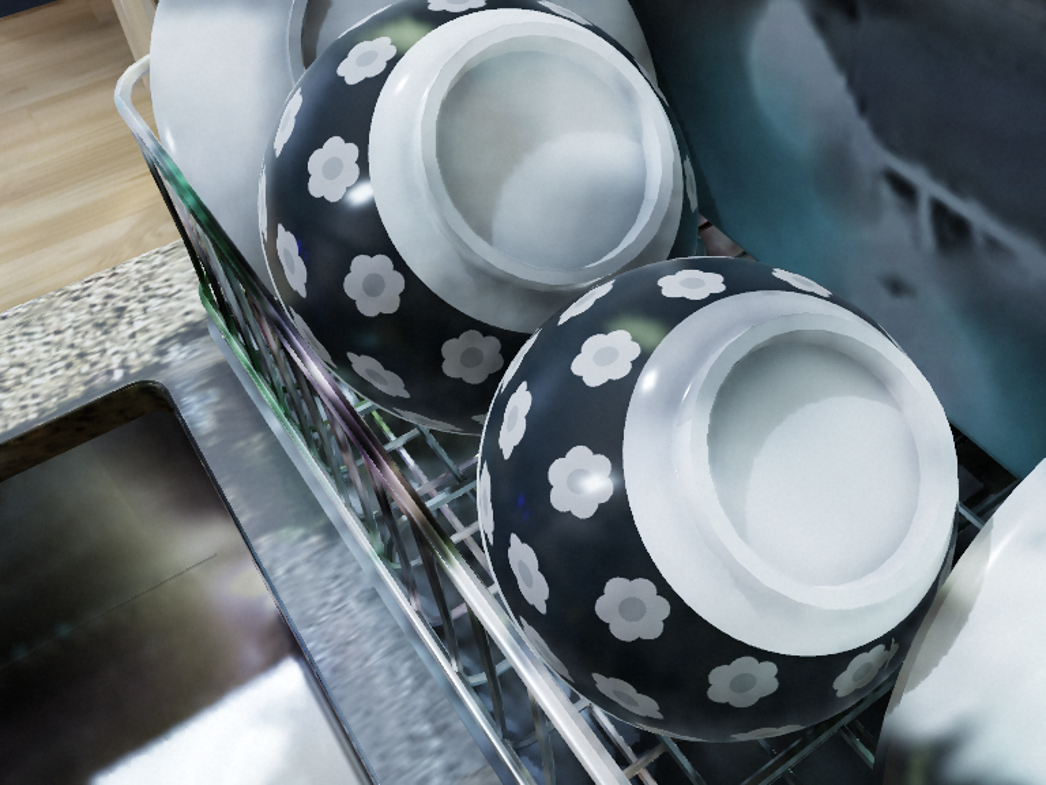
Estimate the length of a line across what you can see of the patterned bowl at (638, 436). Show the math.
Actual span ≈ 12.3 cm
Opposite edges: (717, 256), (717, 742)
Apparent span = 742 - 256 = 486 px
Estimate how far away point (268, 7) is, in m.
0.332
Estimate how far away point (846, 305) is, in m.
0.250
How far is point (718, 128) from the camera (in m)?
0.391
